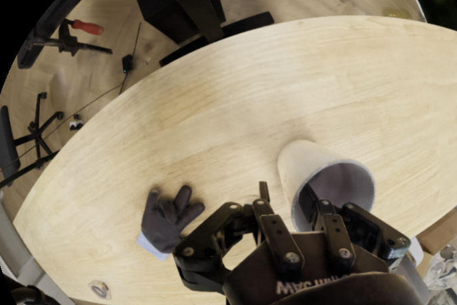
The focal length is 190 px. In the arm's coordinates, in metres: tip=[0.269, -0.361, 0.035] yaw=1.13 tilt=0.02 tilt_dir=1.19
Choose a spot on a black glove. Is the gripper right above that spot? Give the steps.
Black glove: pixel (168, 217)
Spot straight below the gripper: (270, 161)
Offset right in the image ≈ -0.155 m
Offset up in the image ≈ -0.083 m
Image right, in the arm's axes = (cos(yaw), sin(yaw)) = (cos(1.13), sin(1.13)) = (0.427, 0.904)
Image up, in the arm's axes = (-sin(yaw), cos(yaw)) = (-0.904, 0.427)
Move = offset right * image right + offset up * image up = -0.155 * (0.427, 0.904) + (-0.083) * (-0.904, 0.427) = (0.009, -0.176) m
Goal = tip + move = (0.269, -0.361) + (0.009, -0.176) = (0.278, -0.537) m
Distance to move = sqrt(0.009^2 + (-0.176)^2) = 0.176 m
Lined up (within 0.02 m)? 0.176 >= 0.02, so no
